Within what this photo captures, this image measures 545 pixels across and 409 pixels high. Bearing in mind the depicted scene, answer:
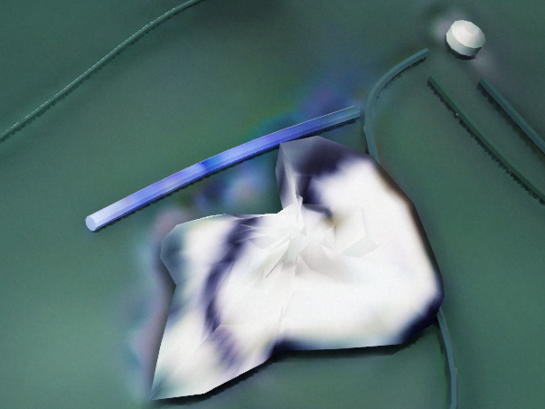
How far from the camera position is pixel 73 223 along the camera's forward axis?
0.411 metres

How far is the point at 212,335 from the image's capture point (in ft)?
1.294

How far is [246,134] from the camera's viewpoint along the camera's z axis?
17.60 inches

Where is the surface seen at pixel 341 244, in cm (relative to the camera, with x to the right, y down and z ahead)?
(1.5, 0.9, 42.1)

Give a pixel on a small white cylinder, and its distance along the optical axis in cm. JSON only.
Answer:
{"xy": [470, 40], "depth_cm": 48.8}

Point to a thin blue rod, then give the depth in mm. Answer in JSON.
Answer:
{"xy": [164, 185], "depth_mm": 423}

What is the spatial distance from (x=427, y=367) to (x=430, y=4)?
0.385ft

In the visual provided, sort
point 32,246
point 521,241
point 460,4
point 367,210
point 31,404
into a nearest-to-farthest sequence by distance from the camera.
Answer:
point 31,404, point 32,246, point 367,210, point 521,241, point 460,4

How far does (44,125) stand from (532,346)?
12.0cm

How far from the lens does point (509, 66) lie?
0.497 m

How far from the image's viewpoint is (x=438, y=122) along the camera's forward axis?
474 mm

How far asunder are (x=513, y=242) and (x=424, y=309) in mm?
43

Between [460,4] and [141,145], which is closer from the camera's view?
[141,145]

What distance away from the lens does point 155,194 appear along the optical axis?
1.382 feet

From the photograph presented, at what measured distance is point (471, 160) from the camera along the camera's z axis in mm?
470

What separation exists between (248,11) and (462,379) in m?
0.109

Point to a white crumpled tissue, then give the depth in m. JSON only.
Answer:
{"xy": [349, 241], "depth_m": 0.421}

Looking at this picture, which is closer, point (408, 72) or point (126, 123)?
point (126, 123)

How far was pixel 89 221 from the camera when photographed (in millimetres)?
411

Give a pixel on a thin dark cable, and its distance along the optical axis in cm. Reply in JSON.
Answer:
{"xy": [539, 144], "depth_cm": 47.8}

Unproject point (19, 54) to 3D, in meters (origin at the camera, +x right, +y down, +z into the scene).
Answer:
(-0.057, -0.034, 0.436)
